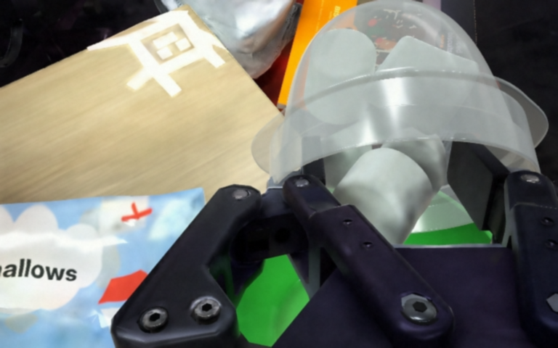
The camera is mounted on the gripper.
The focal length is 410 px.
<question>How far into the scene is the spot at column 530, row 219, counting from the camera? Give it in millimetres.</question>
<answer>94</answer>
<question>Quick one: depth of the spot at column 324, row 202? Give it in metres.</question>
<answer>0.111</answer>
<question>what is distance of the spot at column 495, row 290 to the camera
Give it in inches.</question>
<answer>3.3</answer>
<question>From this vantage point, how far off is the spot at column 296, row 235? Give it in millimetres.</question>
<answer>123</answer>
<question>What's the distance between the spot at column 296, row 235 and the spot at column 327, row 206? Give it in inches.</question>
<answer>0.9</answer>
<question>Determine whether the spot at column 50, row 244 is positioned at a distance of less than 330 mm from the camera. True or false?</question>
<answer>true</answer>
